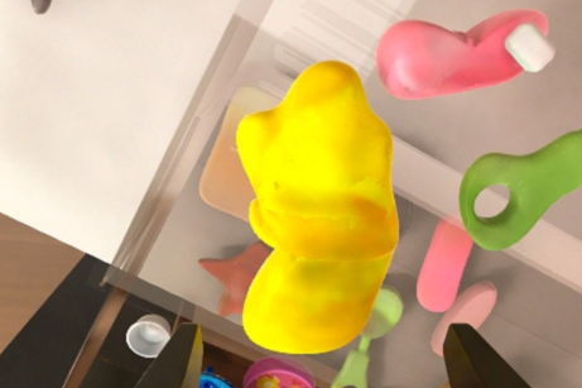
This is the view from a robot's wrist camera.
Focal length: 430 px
From the pink rounded toy at pixel x=490, y=46 to the yellow mold at pixel x=299, y=172 it is 5 centimetres.
In real life, the yellow mold at pixel x=299, y=172 is about 8 centimetres long.
The camera is separated from the yellow mold at pixel x=299, y=172 by 11 centimetres.
The camera sees the pink rounded toy at pixel x=490, y=46 at a depth of 10 centimetres.
The yellow mold at pixel x=299, y=172 is approximately 4 centimetres in width.
